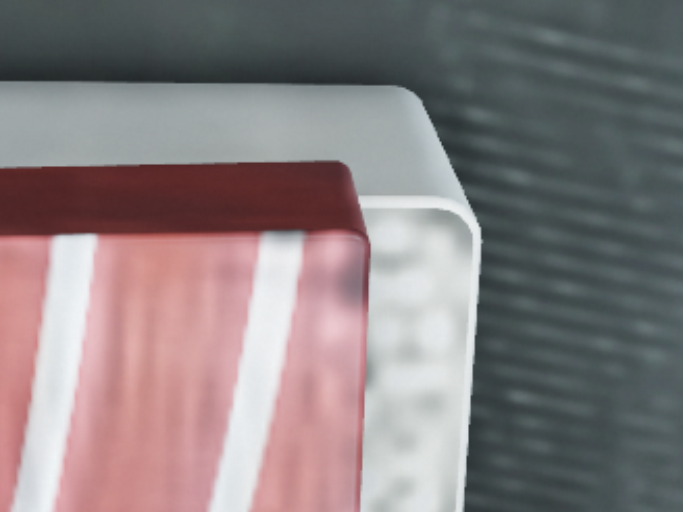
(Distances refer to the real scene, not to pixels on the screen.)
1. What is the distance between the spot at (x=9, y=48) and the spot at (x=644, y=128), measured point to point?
3.8 cm.
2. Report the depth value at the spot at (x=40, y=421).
6.2 cm.
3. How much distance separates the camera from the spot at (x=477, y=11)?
9.0 cm.
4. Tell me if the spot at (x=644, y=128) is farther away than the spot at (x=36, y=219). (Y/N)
Y.
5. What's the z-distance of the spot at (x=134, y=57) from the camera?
9.0 cm.
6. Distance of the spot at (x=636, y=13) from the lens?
9.1 cm.
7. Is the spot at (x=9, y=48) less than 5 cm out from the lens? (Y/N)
N.
